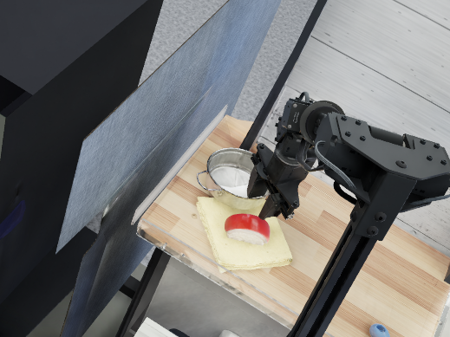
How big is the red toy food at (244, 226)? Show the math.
True size ≈ 6.0 cm
Opposite edges: (224, 222), (270, 233)
Size in pixels = √((270 − 224)² + (233 − 222)²) = 47 px
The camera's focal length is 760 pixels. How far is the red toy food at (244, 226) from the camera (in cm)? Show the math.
Depth = focal length × true size / size in pixels = 760 × 6.0 / 47 = 97.0 cm
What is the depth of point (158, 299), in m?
1.075
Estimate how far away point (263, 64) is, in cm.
223.0
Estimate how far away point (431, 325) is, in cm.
99.3
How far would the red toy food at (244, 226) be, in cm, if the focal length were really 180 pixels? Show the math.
Depth = focal length × true size / size in pixels = 180 × 6.0 / 47 = 23.0 cm
